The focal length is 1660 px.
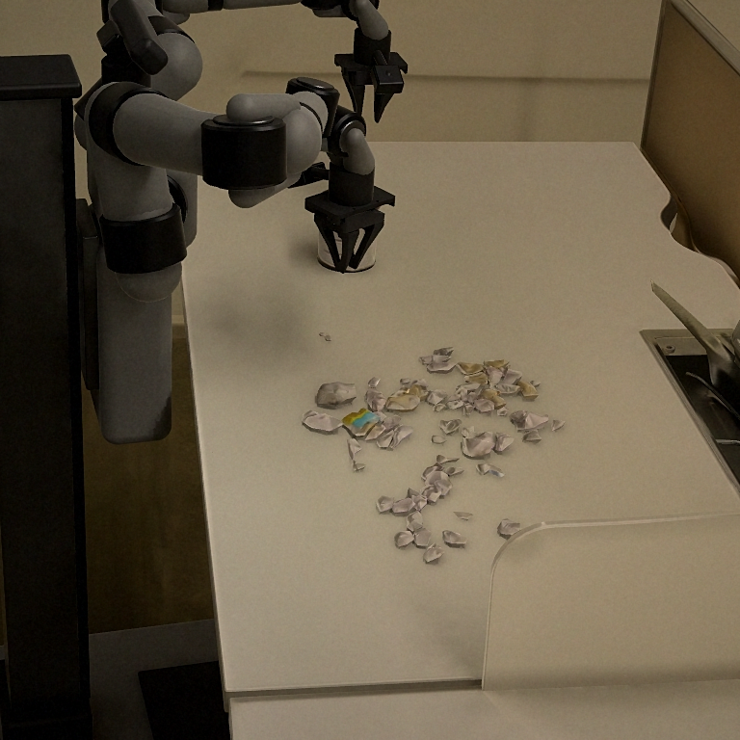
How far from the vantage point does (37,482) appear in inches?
87.02

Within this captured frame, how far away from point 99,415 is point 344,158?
474mm

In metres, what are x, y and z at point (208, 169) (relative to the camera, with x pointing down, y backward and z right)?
(-0.206, -1.702, -0.165)

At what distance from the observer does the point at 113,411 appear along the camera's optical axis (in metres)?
2.152

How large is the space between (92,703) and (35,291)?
0.768 metres

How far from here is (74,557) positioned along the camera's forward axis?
7.507 ft

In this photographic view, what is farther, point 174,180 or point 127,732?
point 127,732

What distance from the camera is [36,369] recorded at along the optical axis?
2.128 metres

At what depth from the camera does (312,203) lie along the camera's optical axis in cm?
207.8

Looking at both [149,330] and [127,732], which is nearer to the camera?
[149,330]

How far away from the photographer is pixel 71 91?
6.416 feet

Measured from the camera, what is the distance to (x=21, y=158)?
1984 mm

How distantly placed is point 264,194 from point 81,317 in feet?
1.605

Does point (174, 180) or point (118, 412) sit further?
point (118, 412)

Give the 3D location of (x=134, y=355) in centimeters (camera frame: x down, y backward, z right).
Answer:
(-1.9, -211.8, -30.0)

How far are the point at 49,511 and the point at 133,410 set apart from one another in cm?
20.1

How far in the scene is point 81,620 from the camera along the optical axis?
235.3 centimetres
